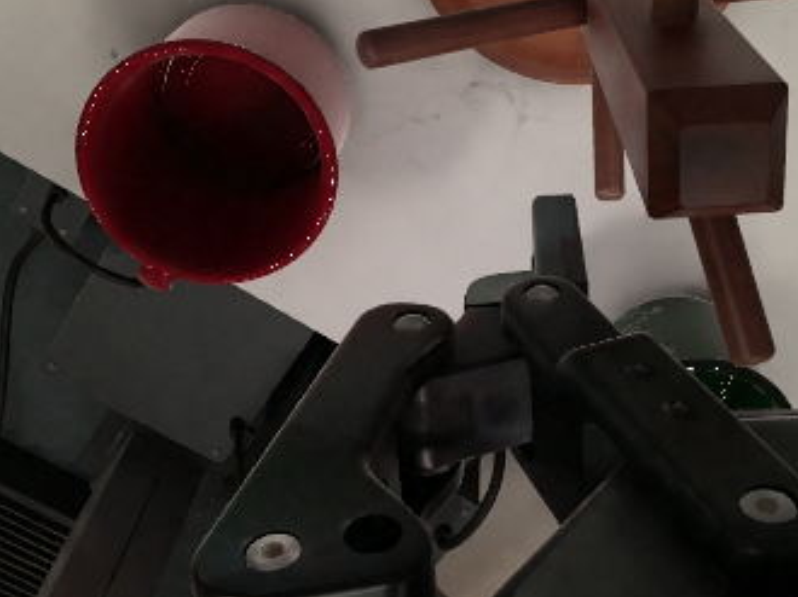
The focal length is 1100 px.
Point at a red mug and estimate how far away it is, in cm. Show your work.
Location: (226, 134)
Endpoints: (101, 224), (345, 78)
Size in pixels = √((345 − 101)² + (224 − 78)²) = 284 px
True size ≈ 11.8 cm
Distance = focal length × true size ÷ size in pixels = 1100 × 11.8 ÷ 284 = 45.7 cm
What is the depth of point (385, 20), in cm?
48.9
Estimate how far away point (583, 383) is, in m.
0.131
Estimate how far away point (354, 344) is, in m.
0.147
